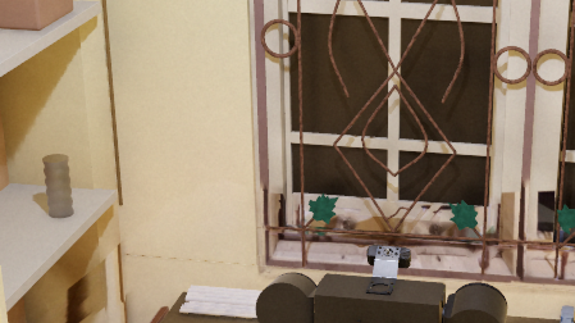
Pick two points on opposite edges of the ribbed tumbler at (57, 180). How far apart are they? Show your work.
Real size ≈ 17.2 cm
Endpoints: (55, 154), (61, 217)
Apparent size = √((61 - 55)² + (217 - 154)²) = 63 px
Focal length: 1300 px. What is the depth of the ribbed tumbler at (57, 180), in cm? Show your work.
Distance from the camera = focal length × real size / apparent size = 1300 × 17.2 / 63 = 354.9 cm
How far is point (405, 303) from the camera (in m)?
2.657
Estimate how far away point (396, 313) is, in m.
2.670
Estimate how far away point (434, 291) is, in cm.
270.4
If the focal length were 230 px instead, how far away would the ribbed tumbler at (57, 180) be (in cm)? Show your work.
Distance from the camera = focal length × real size / apparent size = 230 × 17.2 / 63 = 62.8 cm
